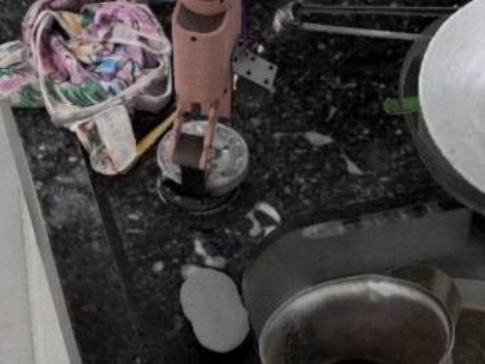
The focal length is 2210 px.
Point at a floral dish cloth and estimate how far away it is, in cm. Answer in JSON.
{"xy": [90, 69], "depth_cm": 191.4}
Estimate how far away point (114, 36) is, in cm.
194.2
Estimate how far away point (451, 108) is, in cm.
181.8
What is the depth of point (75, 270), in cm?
179.5
